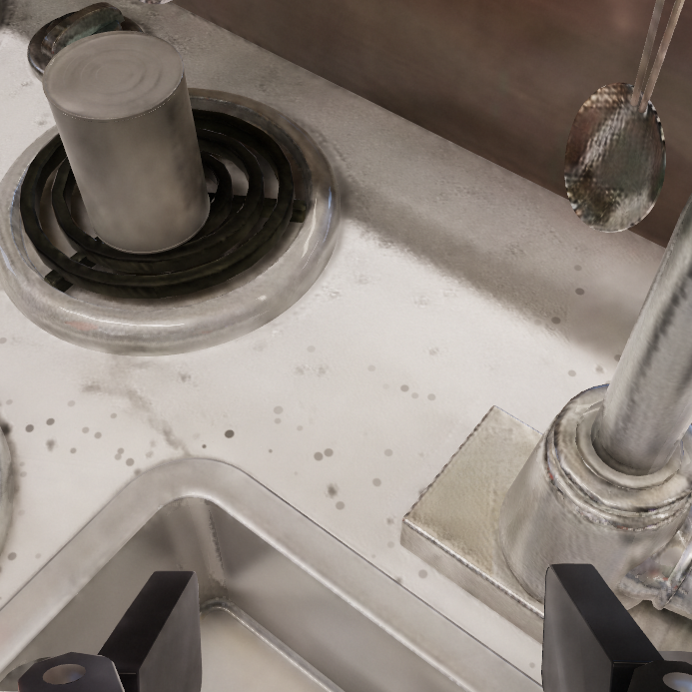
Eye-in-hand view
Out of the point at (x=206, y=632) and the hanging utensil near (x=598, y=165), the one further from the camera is the point at (x=206, y=632).
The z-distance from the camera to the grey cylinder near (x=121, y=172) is 28.6 centimetres.
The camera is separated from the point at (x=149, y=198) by 29.7 centimetres.
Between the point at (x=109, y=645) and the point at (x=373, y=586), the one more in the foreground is the point at (x=109, y=645).
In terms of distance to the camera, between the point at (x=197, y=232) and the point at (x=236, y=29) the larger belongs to the point at (x=236, y=29).
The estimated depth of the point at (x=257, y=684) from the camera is 31.2 centimetres.
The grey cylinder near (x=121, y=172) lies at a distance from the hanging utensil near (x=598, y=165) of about 14.8 centimetres.
